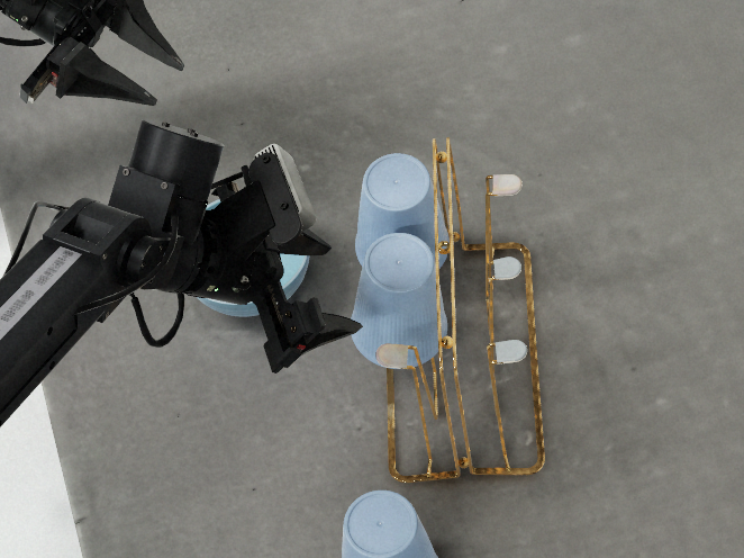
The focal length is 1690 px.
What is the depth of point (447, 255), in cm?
154.7
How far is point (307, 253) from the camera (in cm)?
135.2
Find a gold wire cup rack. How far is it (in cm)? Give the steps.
Pixel: (390, 353)
Edge pixels: (442, 151), (464, 467)
Size in pixels = sqrt((464 - 442)^2 + (467 - 151)^2) = 317 px
Physical size ≈ 26.1 cm
Distance = focal length * physical size / size in pixels = 1690 * 26.1 / 317 = 139.1 cm
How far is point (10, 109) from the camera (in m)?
1.71
